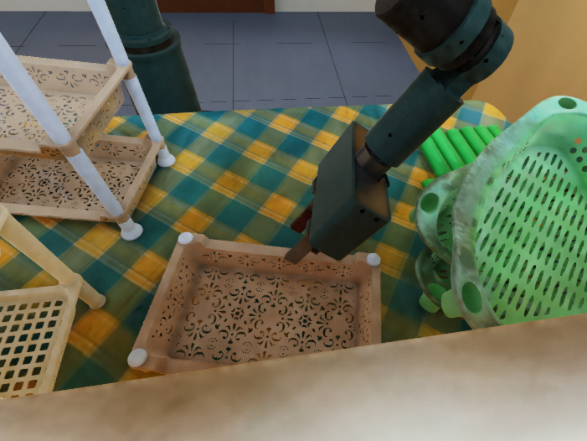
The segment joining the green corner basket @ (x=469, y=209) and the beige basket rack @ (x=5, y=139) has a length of 51.8 cm.
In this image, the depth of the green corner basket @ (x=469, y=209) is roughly 35.8 cm.
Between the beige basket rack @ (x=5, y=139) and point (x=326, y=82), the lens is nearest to the beige basket rack @ (x=5, y=139).
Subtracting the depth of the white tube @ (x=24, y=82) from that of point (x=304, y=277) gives 15.8 cm.
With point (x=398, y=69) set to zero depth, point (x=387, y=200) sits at -168.1 cm.
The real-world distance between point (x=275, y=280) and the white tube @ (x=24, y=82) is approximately 33.7 cm.
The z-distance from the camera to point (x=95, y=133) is 44.3 cm.
